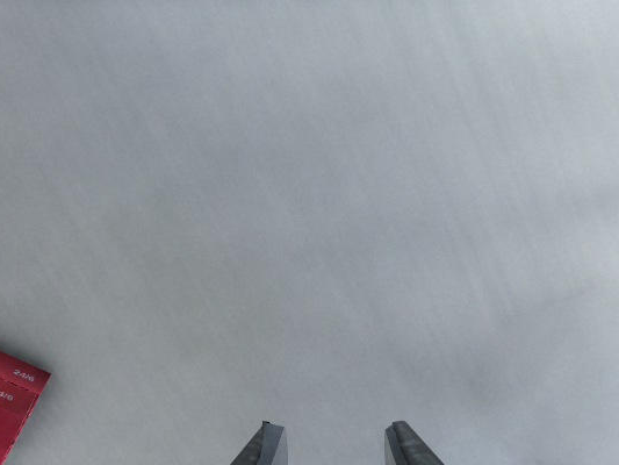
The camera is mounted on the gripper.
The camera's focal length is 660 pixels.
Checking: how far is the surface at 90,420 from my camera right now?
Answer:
about 27.9 centimetres
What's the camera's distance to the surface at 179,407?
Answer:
about 28.0 centimetres
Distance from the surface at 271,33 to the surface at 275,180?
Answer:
about 5.5 centimetres
